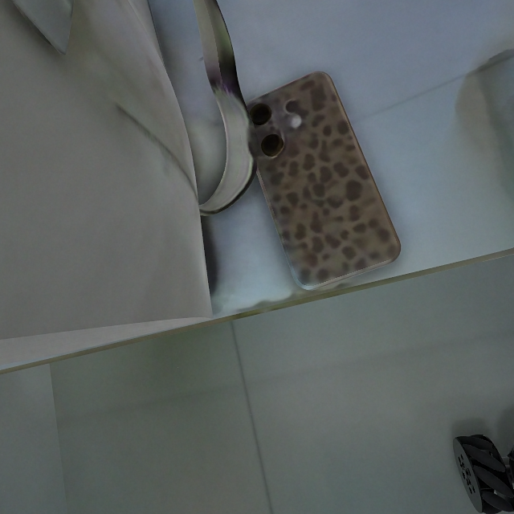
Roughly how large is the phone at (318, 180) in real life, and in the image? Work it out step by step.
Real size: about 15.0 cm
Edges: (285, 84), (352, 277)
Size in pixels = sqrt((352 - 285)^2 + (277 - 84)^2) = 204 px
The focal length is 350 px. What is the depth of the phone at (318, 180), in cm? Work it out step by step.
Distance = focal length * real size / size in pixels = 350 * 15.0 / 204 = 25.7 cm
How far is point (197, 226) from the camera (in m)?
0.195
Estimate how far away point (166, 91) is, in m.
0.177
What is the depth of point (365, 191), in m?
0.239
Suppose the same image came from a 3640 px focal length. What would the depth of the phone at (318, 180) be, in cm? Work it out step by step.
Distance = focal length * real size / size in pixels = 3640 * 15.0 / 204 = 267.6 cm
